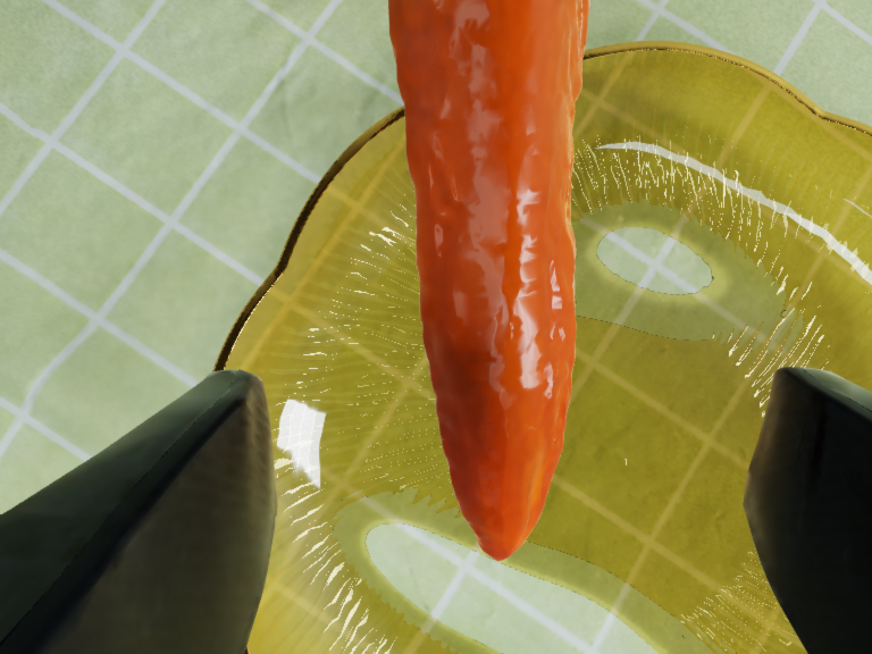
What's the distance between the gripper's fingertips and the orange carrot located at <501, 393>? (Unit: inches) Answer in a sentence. The distance separating the orange carrot located at <501, 393> from the fingertips is 1.0 inches.
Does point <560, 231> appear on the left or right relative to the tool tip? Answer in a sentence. To reach point <560, 231>, the hand has to go right.
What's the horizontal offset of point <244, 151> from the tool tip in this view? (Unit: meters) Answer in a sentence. Lining my fingers up with point <244, 151> takes a sideways move of 0.075 meters left.
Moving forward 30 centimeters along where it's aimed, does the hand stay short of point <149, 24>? no
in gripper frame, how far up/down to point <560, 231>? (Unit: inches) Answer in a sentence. For the arm to point straight at point <560, 231>, its up/down shift in the gripper frame is 0.5 inches up.
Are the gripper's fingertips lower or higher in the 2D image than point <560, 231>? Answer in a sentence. In the 2D image, the gripper's fingertips appear lower than point <560, 231>.
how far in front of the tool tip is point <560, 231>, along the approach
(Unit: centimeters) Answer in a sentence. Along where the gripper points, the separation between its tips and point <560, 231> is 4.0 centimeters.
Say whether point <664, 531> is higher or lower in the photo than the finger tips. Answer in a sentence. In the photo, point <664, 531> appears lower than the finger tips.
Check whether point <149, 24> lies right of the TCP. no
